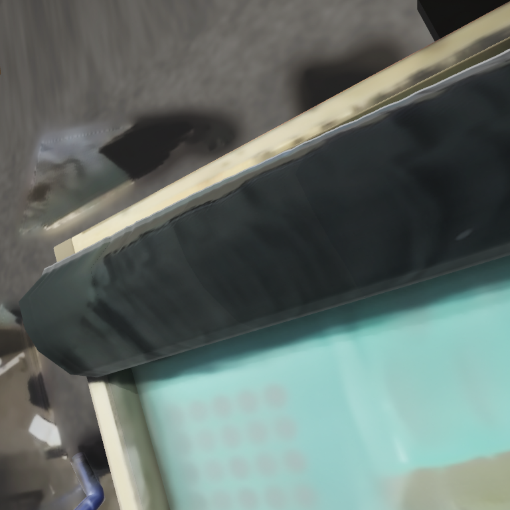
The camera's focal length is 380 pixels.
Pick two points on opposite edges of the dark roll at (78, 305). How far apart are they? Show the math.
True span: about 11.8 cm
Opposite edges: (57, 262), (111, 373)
Span in the image = sqrt((111 - 57)^2 + (373 - 262)^2) = 123 px
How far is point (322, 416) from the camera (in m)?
0.324
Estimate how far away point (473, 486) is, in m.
0.275
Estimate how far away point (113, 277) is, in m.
0.307
